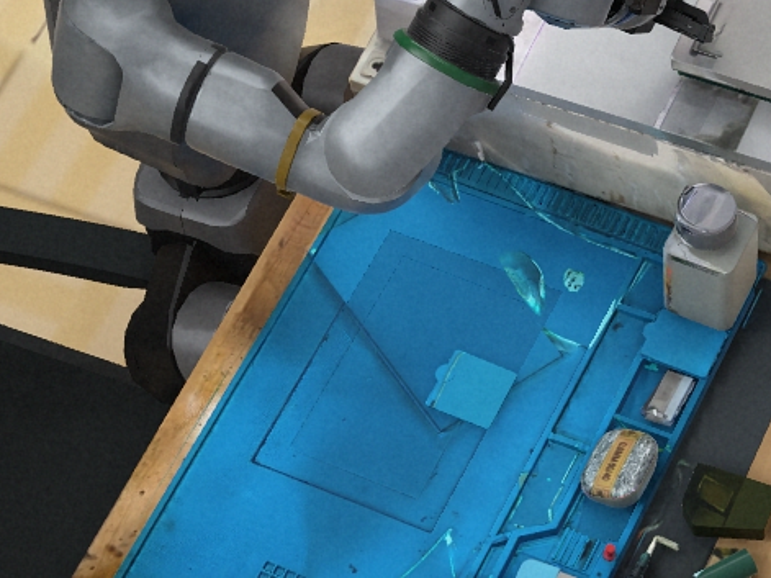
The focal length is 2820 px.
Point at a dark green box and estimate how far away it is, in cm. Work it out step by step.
Position in the image: (734, 516)
Endpoints: (684, 495), (770, 522)
Size in the image = √((770 - 684)² + (522 - 495)²) = 90 px
True size ≈ 5.9 cm
Depth = focal length × true size / size in the image = 2820 × 5.9 / 90 = 184.9 cm
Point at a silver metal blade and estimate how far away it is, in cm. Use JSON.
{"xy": [668, 385], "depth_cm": 190.3}
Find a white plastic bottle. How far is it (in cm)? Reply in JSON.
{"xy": [711, 303], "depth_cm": 188.9}
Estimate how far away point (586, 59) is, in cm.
191.9
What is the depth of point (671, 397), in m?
1.90
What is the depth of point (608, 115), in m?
1.90
